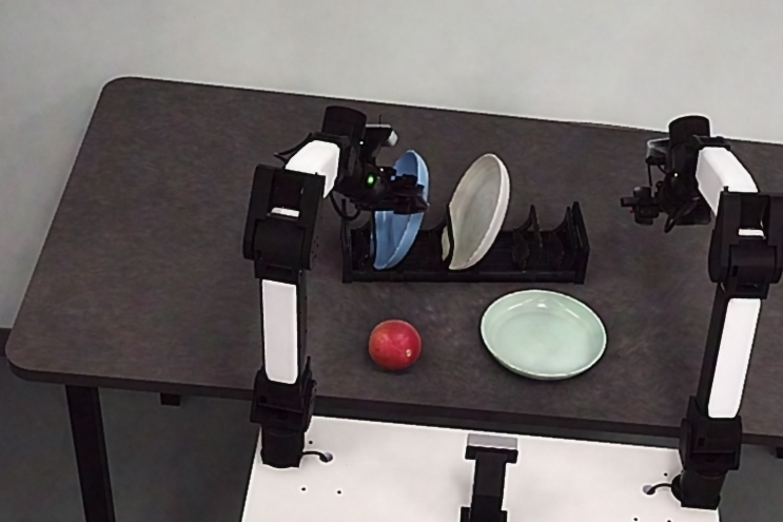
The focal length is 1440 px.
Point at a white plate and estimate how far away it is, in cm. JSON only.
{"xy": [477, 221], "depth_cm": 235.6}
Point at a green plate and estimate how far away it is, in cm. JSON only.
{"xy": [543, 341], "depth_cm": 228.2}
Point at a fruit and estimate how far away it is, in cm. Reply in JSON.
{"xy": [388, 344], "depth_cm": 215.2}
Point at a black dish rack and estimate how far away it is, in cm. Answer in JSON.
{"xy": [548, 250], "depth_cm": 242.7}
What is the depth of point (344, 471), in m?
2.053
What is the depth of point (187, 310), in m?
2.242
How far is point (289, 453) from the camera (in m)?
2.027
